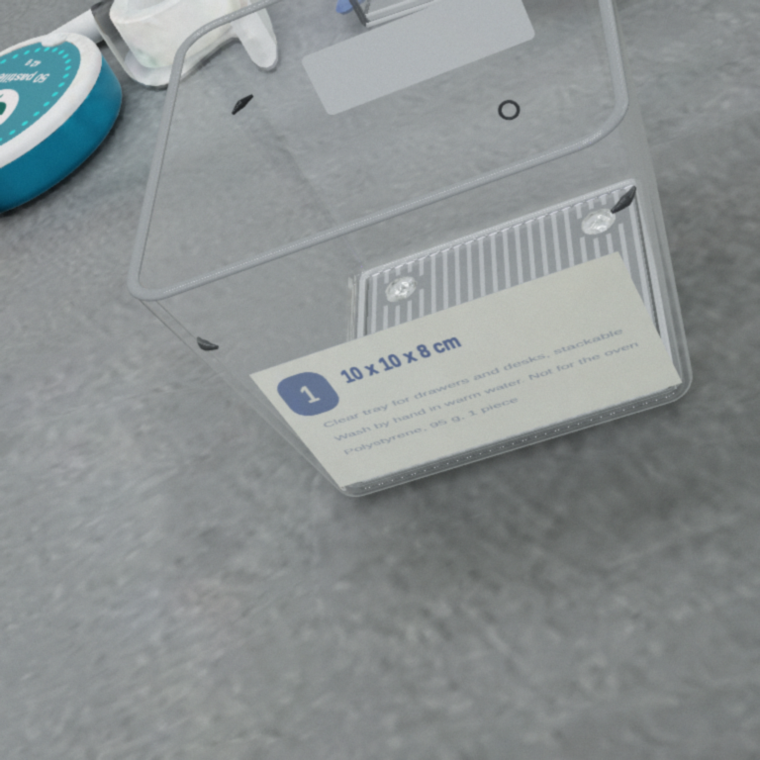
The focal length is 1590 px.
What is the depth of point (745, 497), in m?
0.308
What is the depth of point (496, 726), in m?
0.292
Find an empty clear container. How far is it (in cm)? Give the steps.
Pixel: (453, 313)
Edge pixels: (127, 289), (654, 172)
Apparent span = sqrt((654 - 127)**2 + (289 - 172)**2) = 540 px
Physical span ~ 10.2 cm
Distance from the camera = focal length * physical span / apparent span = 1590 * 10.2 / 540 = 30.0 cm
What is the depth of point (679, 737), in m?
0.276
